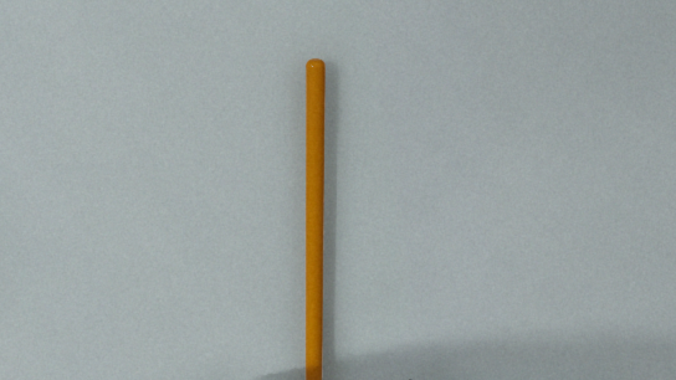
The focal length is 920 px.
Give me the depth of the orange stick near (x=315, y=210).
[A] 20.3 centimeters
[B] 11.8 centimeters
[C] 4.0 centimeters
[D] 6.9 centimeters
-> A
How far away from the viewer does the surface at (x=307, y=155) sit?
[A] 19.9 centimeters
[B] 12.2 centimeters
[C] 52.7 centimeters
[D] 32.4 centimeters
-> A
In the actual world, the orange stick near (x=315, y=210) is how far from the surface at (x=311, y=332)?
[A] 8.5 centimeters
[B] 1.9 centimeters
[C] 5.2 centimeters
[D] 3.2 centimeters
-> D
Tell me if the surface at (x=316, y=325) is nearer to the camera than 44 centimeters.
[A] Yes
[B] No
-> A
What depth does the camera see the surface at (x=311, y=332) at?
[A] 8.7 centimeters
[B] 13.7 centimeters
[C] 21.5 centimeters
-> C
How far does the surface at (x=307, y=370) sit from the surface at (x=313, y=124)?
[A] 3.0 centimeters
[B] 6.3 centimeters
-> B
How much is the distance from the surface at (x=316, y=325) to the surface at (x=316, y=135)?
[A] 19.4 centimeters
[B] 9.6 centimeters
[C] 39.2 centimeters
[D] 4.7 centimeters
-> D
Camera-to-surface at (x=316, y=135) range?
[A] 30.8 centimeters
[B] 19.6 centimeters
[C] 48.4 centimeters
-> B
